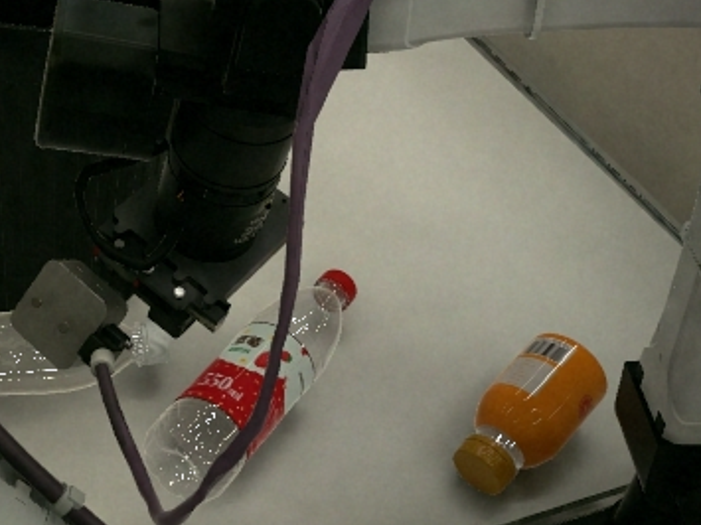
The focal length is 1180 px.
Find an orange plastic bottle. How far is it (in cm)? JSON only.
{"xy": [551, 362], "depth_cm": 82.5}
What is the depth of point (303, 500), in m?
0.802
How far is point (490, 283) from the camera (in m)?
0.990
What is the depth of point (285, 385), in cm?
81.1
